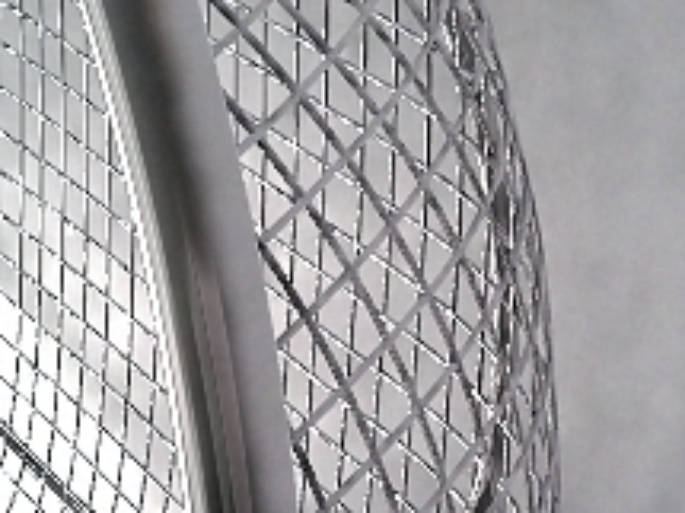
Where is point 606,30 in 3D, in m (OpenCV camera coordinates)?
(0.024, -0.021, 0.187)

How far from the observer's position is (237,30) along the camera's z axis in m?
0.128

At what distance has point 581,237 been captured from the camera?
19.6 cm

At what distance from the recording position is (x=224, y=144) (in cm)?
12.0

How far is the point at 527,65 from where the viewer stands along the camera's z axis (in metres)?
0.198

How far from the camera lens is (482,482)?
19.8 cm

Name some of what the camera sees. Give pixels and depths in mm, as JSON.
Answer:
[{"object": "silver wire mesh basket", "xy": [250, 469], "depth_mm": 120}]

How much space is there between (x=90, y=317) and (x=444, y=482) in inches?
6.24

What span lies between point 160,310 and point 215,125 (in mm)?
11

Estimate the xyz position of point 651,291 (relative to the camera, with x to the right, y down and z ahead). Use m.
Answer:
(0.029, 0.003, 0.189)

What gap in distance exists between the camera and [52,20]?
0.287 metres

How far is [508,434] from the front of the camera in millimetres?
190

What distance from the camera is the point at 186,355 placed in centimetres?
11.9
